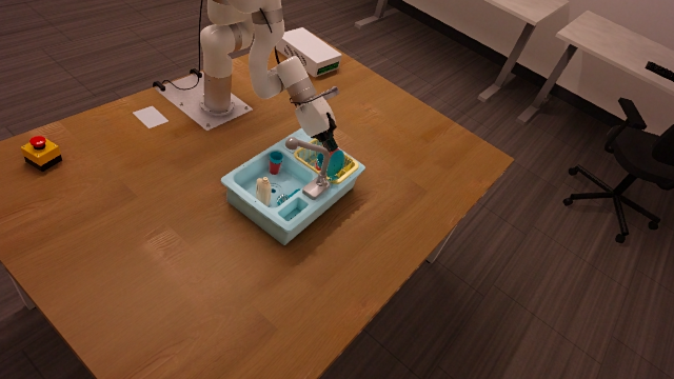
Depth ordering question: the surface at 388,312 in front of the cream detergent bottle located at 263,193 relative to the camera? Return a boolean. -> False
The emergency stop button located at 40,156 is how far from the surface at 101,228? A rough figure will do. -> My estimate is 0.3 m.
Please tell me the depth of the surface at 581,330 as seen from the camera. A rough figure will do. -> 2.3 m, roughly.
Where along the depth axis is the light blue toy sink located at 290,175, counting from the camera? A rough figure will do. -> Around 1.5 m.
